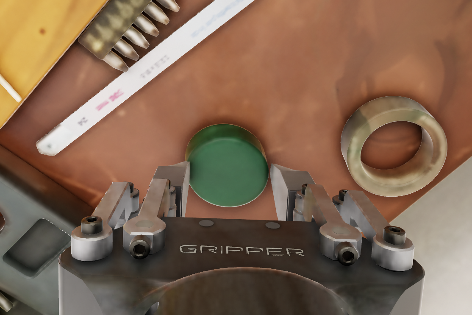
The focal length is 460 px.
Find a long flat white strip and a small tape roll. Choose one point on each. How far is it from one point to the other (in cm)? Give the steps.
Long flat white strip: at (151, 61), depth: about 22.0 cm
Small tape roll: at (403, 174), depth: about 23.6 cm
Gap across the image: about 14.0 cm
Depth gap = 23.6 - 22.0 = 1.6 cm
Total distance = sqrt(gap across the image^2 + depth gap^2) = sqrt(14.0^2 + 1.6^2) = 14.1 cm
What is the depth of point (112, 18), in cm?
20.6
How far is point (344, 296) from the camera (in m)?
0.101
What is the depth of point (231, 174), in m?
0.226
